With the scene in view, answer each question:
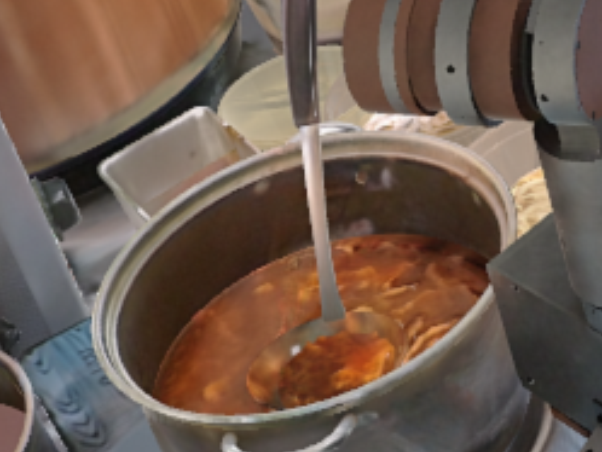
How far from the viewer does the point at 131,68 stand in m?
1.433

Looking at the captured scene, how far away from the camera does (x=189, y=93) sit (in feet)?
4.893

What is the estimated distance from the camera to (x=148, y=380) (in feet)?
3.492

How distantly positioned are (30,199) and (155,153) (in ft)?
0.527

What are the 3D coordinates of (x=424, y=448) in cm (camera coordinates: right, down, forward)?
(6.3, 11.4, 95.4)

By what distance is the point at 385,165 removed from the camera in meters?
1.087

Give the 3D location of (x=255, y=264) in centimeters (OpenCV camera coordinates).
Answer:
(-2.8, 2.3, 112.9)

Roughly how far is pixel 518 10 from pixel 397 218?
412 mm

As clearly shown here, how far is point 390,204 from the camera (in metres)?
1.104

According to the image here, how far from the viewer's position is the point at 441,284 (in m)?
1.065

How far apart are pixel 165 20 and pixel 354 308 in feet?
1.459

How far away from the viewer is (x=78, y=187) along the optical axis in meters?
1.471

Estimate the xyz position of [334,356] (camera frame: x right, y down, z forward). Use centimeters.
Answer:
(1.9, 7.3, 104.4)

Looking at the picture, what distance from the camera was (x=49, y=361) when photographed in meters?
1.202

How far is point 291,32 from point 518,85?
0.421 m

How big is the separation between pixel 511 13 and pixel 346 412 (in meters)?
0.288

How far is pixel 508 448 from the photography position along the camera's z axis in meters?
1.011
